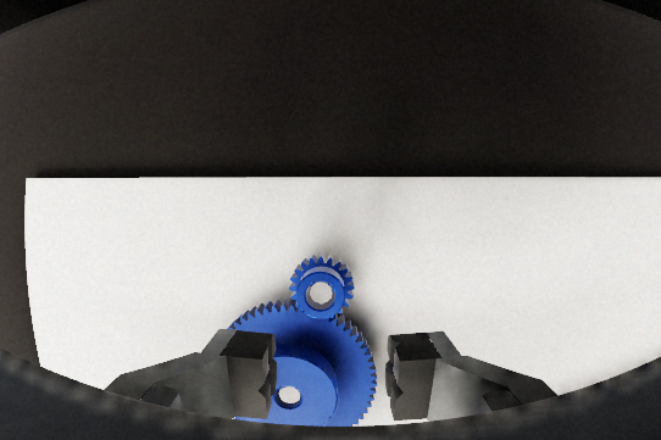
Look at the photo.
The spot at x=20, y=323 relative to the end effector axis, up/down, as seen from the wrist camera in cm? Reply in plain English.
=> A correction of 3.5 centimetres down.
What's the hand-relative offset to the spot at x=638, y=199 in cm? Reply in plain English.
=> Roughly 15.5 centimetres right, 3.8 centimetres up and 4.1 centimetres forward.
Determine if the spot at x=20, y=323 is positioned left of the end effector.
=> yes
